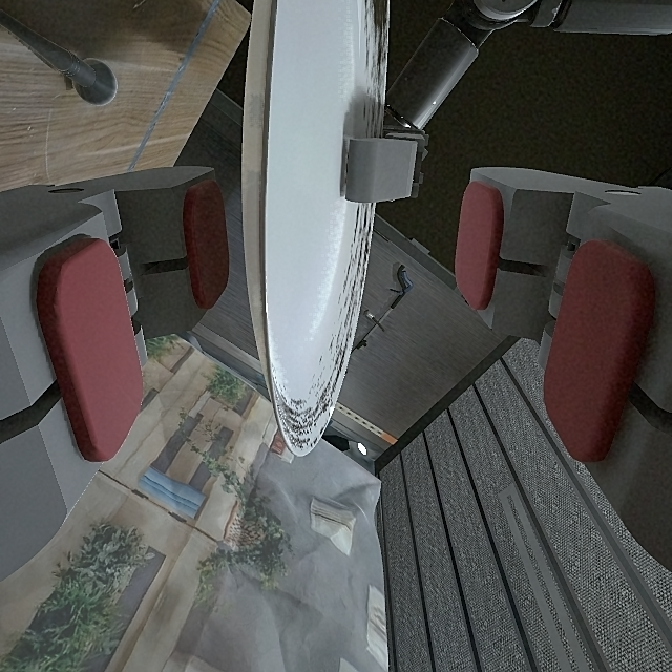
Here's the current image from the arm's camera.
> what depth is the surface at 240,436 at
1.079 m
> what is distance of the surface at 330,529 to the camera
1.011 m
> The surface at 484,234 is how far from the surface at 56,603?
0.764 m
